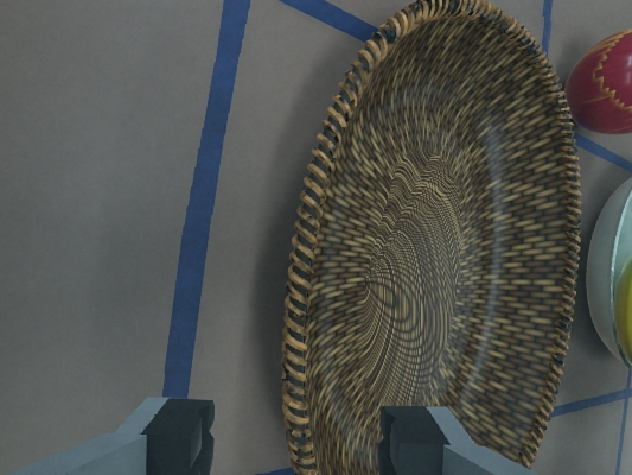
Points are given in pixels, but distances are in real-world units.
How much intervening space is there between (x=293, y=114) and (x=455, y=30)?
3.72 inches

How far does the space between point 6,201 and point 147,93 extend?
0.064 m

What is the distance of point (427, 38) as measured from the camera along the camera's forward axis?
18.5 cm

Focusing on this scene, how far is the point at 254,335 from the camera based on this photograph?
7.00 inches

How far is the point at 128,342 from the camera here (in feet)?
0.488

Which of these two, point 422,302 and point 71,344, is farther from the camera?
point 422,302

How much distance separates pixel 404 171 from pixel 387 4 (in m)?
0.094

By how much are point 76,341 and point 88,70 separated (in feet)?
0.337

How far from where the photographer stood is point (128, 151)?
5.69 inches

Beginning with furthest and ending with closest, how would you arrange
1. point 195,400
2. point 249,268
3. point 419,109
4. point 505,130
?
point 505,130 > point 419,109 > point 249,268 > point 195,400

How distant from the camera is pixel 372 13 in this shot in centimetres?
20.3

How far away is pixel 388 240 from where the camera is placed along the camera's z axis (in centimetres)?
21.4

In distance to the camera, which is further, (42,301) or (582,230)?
(582,230)

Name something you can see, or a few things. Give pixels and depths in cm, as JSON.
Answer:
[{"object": "apple", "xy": [630, 64], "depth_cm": 25.8}]

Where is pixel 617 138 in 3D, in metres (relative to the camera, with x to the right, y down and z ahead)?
(0.294, -0.097, 0.366)

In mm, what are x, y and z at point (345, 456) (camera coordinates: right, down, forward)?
(16, 119, 201)

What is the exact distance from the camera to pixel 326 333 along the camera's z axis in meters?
0.196

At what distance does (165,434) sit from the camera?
0.222 ft
